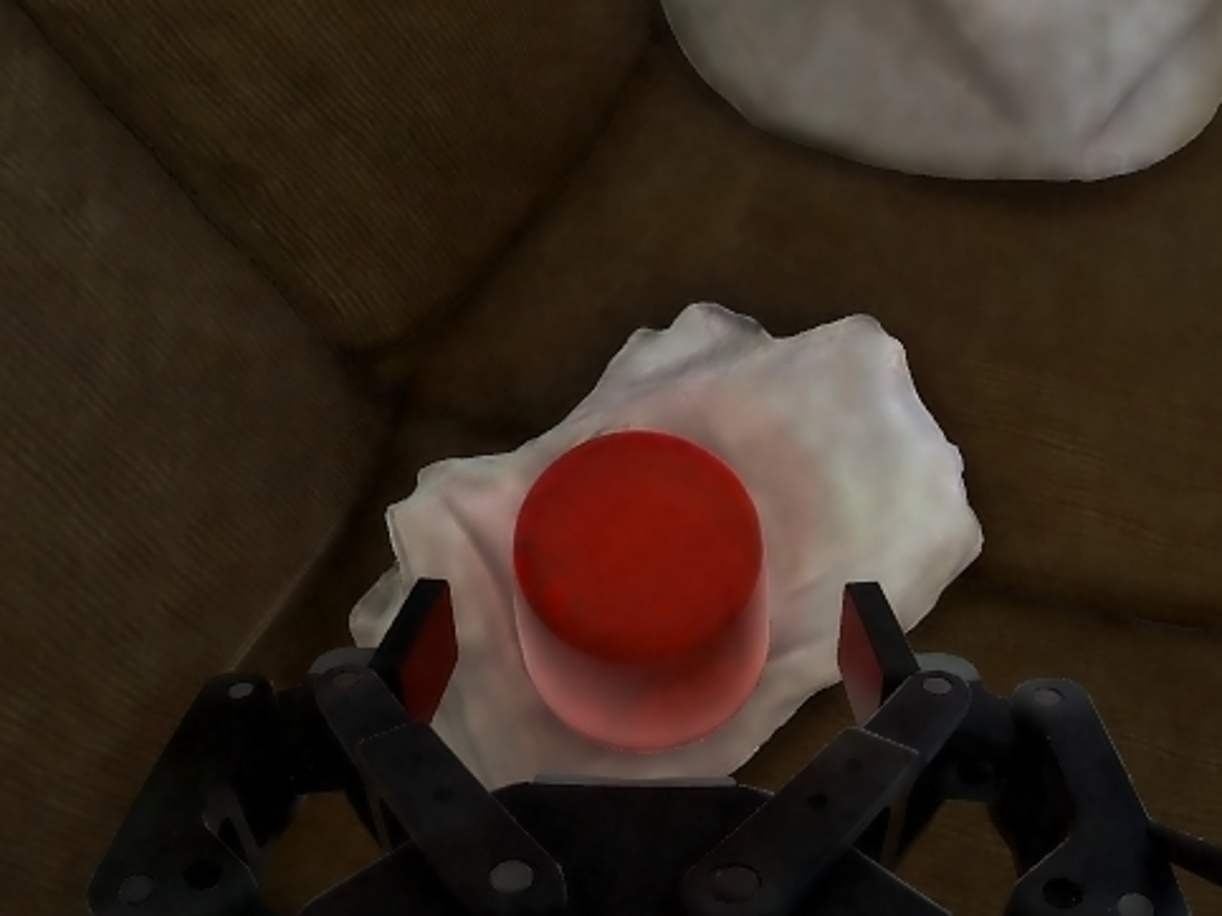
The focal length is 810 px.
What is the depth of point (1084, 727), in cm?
10.8
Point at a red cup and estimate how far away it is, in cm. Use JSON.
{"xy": [681, 603], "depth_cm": 16.5}
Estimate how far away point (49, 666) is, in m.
0.160
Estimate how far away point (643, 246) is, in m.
0.356
